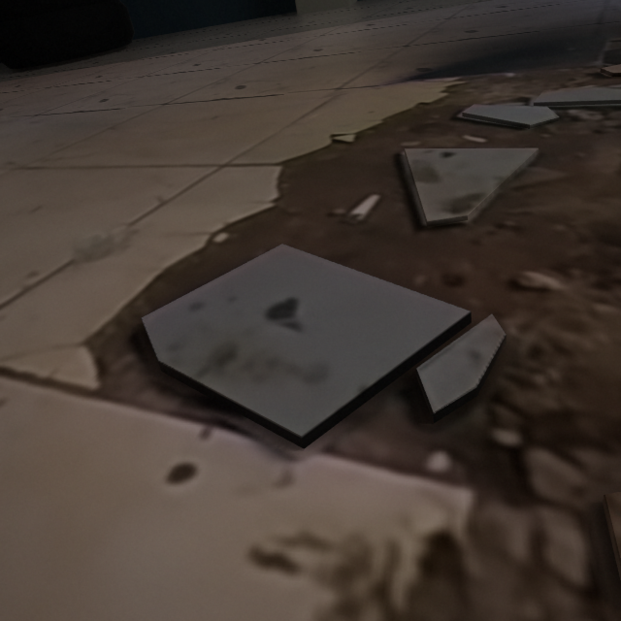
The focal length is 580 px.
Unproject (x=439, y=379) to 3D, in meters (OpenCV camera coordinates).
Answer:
(0.065, 0.035, 0.293)

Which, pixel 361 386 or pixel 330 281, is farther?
pixel 330 281

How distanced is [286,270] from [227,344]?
95 millimetres

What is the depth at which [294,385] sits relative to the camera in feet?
1.002

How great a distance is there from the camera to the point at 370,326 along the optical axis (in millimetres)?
342

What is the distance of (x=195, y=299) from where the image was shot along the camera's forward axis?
40.9 centimetres

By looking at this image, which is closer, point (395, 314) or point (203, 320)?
point (395, 314)

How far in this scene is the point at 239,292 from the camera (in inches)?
16.03

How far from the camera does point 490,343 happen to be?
0.312m

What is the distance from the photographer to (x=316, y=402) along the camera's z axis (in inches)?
11.46

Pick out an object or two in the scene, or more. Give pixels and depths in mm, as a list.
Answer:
- grey broken tile (319, 342): 337 mm
- small grey tile shard (467, 365): 299 mm

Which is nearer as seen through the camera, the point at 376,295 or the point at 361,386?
the point at 361,386

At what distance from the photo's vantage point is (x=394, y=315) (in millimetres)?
347

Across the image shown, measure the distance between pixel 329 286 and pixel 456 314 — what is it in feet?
0.305

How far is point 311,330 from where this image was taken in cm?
34.9

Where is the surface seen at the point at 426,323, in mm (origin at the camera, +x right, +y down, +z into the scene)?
(67, 8, 334)

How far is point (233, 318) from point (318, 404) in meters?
0.111
